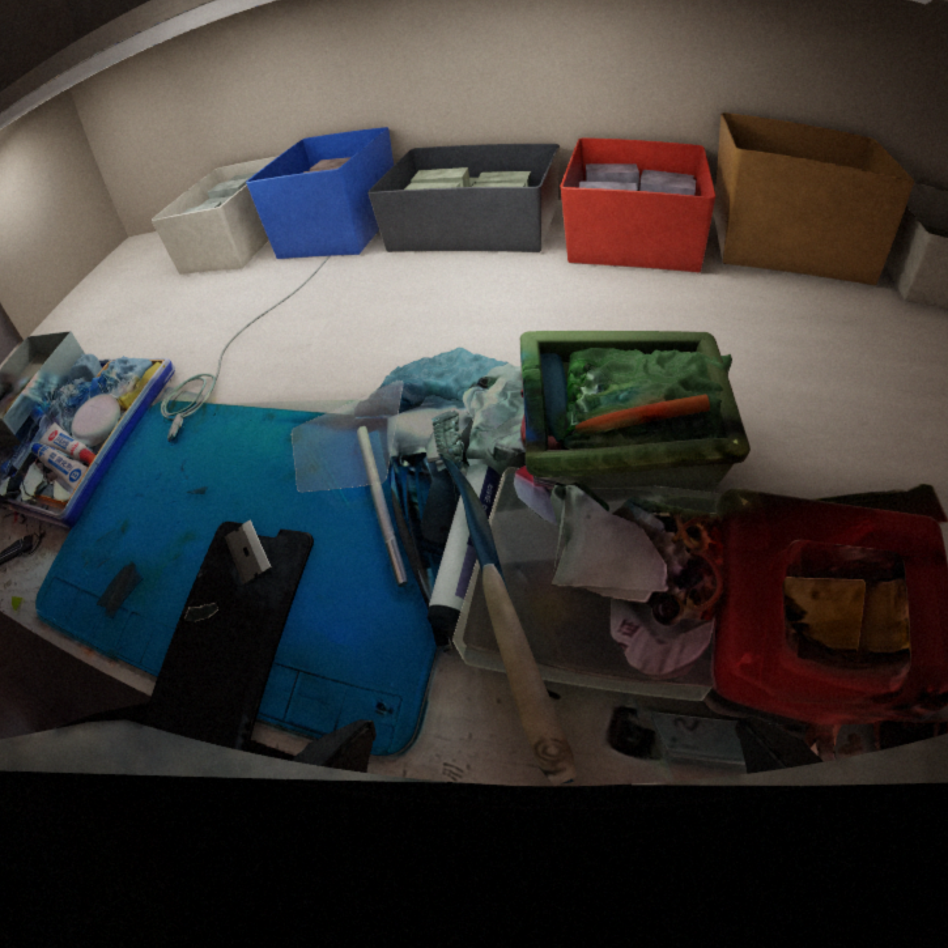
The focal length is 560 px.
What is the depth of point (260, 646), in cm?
24.5
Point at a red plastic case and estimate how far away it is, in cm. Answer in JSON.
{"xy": [866, 590], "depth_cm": 20.7}
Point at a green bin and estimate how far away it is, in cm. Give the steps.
Position in the image: (664, 381)
Edge pixels: (524, 411), (739, 411)
Size in the image = 739 - 524 = 215 px
True size ≈ 10.3 cm
Distance = focal length · true size / size in the image = 560 · 10.3 / 215 = 26.8 cm
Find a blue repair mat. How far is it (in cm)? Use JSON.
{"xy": [332, 651], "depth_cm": 24.7}
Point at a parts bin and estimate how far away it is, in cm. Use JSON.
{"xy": [828, 222], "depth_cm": 40.4}
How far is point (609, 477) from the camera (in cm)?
26.2
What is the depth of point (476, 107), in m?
0.482
